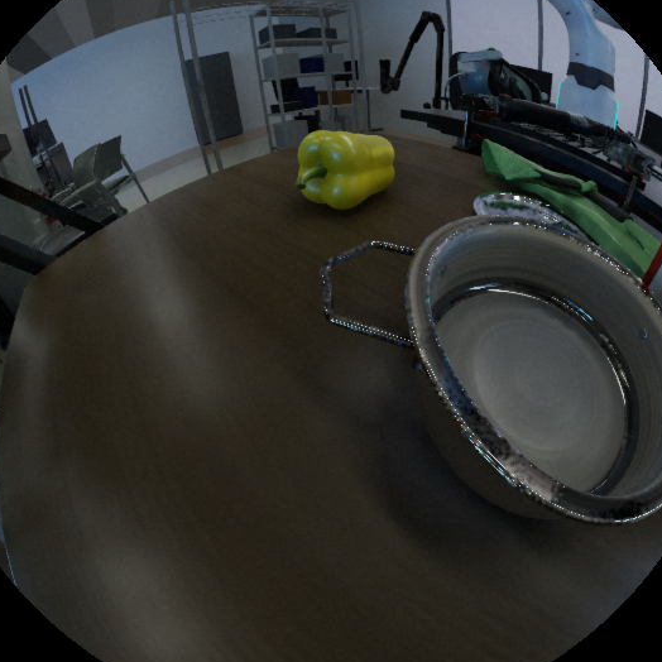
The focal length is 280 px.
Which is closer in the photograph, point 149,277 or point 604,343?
point 604,343

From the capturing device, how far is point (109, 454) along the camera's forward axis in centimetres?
6.6

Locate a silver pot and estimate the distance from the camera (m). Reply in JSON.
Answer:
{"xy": [552, 341], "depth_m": 0.081}

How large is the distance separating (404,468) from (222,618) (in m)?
0.060

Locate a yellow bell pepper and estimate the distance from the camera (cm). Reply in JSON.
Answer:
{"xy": [353, 177], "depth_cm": 13.1}

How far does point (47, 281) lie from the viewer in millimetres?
146

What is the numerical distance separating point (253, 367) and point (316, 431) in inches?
1.17

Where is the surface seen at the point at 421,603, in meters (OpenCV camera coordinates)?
(0.020, 0.061, 0.041)

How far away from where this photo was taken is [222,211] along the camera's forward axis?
16.9 centimetres

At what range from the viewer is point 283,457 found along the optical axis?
68mm

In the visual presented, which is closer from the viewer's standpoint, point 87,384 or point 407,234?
point 87,384

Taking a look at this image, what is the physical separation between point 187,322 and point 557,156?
1.494 feet

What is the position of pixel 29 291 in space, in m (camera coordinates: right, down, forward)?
(-0.256, -0.029, 0.142)

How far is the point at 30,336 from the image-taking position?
105 mm

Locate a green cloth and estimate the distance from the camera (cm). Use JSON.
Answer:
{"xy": [634, 257], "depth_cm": 11.0}

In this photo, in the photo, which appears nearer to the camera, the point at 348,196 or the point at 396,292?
the point at 396,292

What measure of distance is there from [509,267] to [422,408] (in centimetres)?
7.0

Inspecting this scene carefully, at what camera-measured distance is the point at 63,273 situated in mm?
148

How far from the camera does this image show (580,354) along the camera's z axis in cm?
7.6

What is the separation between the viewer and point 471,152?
35.4cm
